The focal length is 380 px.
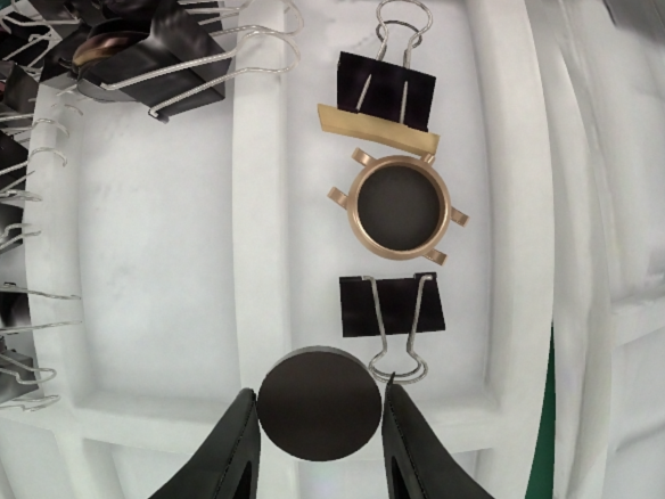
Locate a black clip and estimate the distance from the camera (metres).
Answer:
(401, 123), 0.149 metres

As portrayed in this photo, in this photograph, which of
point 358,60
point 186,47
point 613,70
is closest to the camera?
point 186,47

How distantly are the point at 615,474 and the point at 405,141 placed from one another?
238mm

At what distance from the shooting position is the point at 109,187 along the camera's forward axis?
15.8 centimetres

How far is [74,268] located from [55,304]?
2.3 cm

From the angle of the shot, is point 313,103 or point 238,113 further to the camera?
point 313,103

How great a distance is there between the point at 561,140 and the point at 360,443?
14.7 centimetres

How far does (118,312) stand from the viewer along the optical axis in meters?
0.159

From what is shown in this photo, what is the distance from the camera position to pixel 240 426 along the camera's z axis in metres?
0.077

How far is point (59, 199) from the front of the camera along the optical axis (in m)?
0.142

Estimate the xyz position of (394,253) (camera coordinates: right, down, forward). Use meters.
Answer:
(0.024, 0.001, 0.141)

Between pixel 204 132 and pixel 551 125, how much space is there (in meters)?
0.157

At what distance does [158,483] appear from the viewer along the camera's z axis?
0.161 m

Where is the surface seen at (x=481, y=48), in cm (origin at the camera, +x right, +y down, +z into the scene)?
(6.8, -9.3, 14.7)

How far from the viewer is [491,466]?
140 millimetres

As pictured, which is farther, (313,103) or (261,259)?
(313,103)

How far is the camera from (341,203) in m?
0.145

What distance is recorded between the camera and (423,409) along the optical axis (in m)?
0.149
